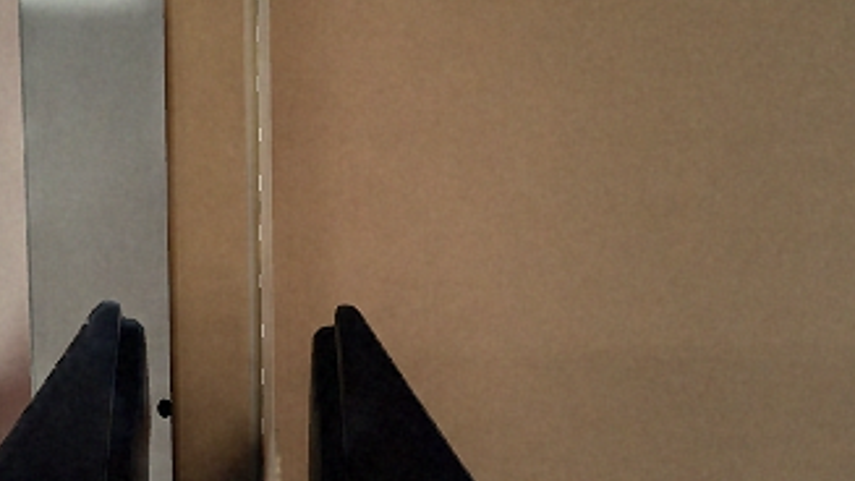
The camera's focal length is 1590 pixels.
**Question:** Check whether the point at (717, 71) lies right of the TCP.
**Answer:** Yes.

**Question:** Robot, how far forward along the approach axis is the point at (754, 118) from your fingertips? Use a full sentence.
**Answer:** Ignoring sideways offset, the point at (754, 118) is ahead of the fingertips along the approach axis by 2.0 in.

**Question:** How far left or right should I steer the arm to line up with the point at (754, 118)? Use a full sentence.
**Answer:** The arm's lateral step to align the jaws with the point at (754, 118) is 2.0 in to the right.

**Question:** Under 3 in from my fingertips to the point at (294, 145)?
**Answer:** Yes.

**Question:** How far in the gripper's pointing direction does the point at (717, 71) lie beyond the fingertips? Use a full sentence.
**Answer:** Counting only the direction the gripper points, the point at (717, 71) is ahead of the jaw tips by 2.1 in.

